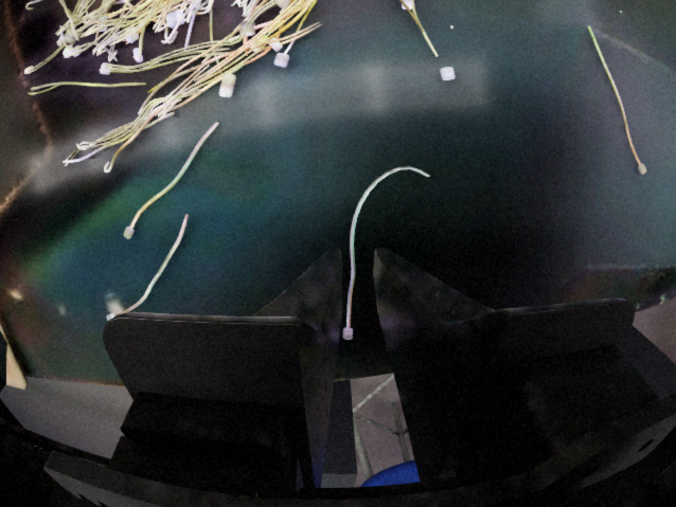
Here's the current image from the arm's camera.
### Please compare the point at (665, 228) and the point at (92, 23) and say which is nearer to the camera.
the point at (92, 23)

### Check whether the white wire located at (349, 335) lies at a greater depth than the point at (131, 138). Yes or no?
yes

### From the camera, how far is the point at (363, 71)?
10.2 centimetres

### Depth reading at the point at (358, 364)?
14.6 centimetres

